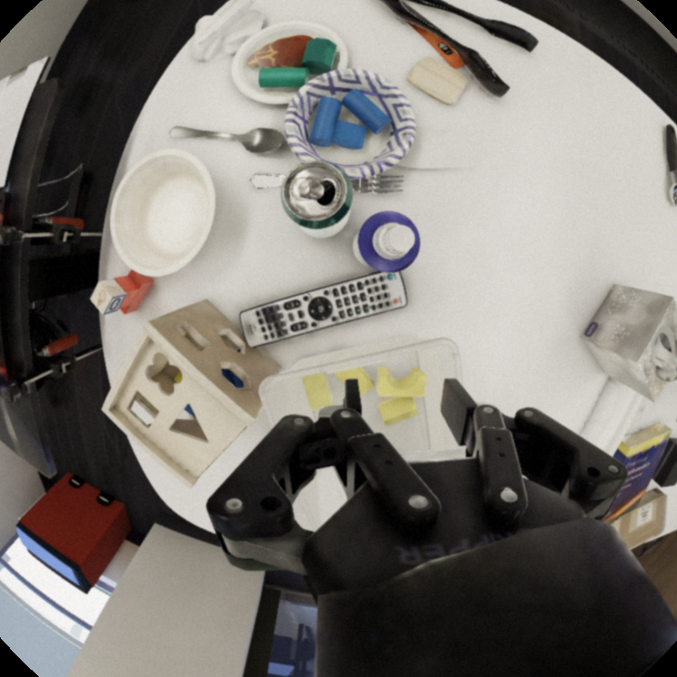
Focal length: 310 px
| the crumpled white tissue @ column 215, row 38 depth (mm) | 266 |
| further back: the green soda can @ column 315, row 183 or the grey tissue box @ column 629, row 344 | grey tissue box |
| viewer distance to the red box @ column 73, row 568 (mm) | 885 |
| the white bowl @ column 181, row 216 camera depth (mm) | 353 |
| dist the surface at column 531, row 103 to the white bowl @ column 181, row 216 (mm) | 525 |
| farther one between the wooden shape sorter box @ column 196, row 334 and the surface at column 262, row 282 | surface at column 262, row 282 |
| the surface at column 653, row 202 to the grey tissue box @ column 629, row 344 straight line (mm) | 322 |
